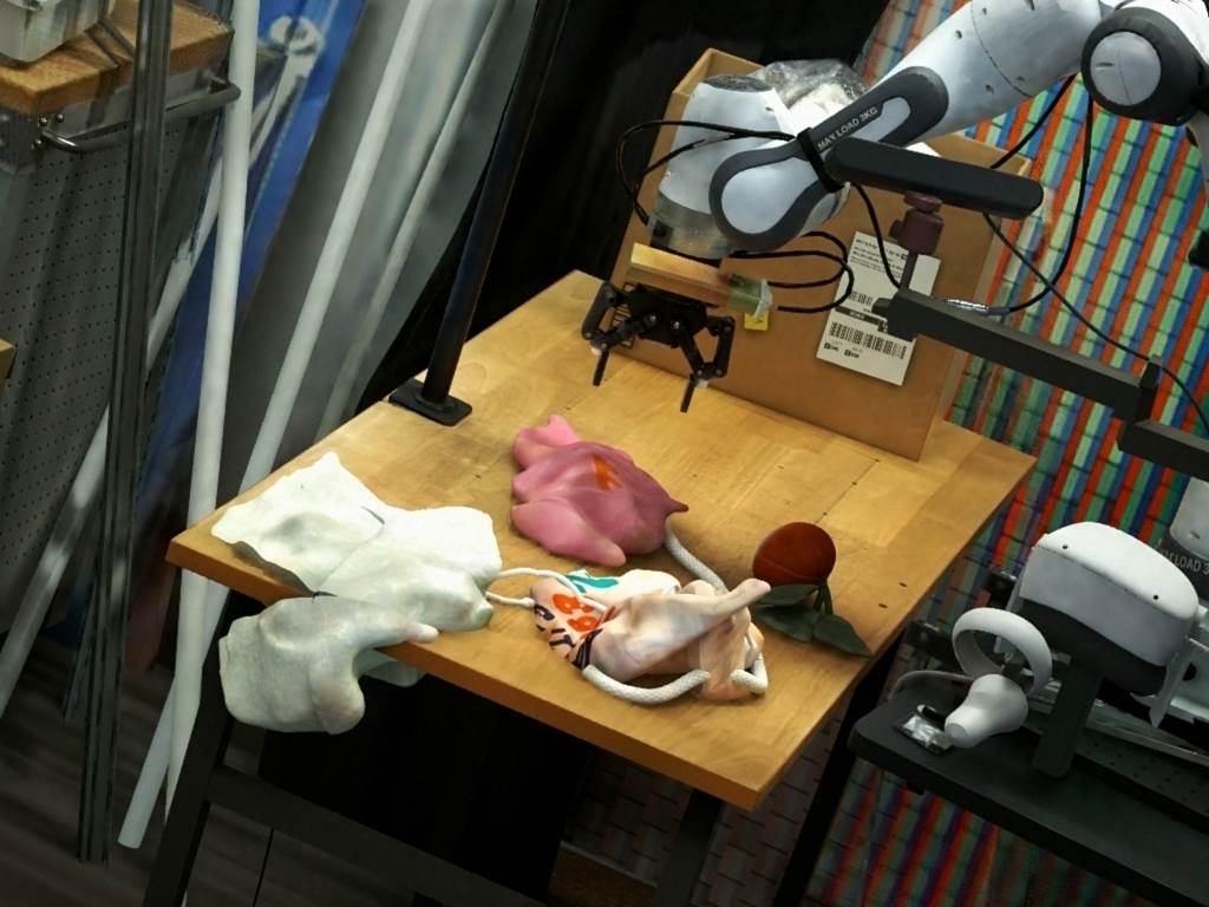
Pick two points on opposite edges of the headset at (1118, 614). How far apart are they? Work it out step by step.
True span ≈ 17.8 cm
Edges: (1028, 555), (1190, 661)
Apparent span = sqrt((1190 - 1028)^2 + (661 - 555)^2) = 194 px
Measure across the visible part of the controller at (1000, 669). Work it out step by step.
True span ≈ 11.4 cm
Edges: (995, 734), (1005, 611)
Apparent span = sqrt((1005 - 995)^2 + (734 - 611)^2) = 123 px
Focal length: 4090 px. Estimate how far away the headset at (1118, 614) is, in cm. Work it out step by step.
Depth = focal length * true span / apparent span = 4090 * 17.8 / 194 = 375.3 cm
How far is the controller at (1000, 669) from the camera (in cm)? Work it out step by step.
Depth = focal length * true span / apparent span = 4090 * 11.4 / 123 = 379.1 cm
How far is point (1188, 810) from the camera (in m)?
3.827
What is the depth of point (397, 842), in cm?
391.0
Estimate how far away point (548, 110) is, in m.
5.005
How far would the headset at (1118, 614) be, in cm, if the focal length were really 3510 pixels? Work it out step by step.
Depth = focal length * true span / apparent span = 3510 * 17.8 / 194 = 322.1 cm
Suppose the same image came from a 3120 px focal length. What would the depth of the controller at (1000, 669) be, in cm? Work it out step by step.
Depth = focal length * true span / apparent span = 3120 * 11.4 / 123 = 289.2 cm
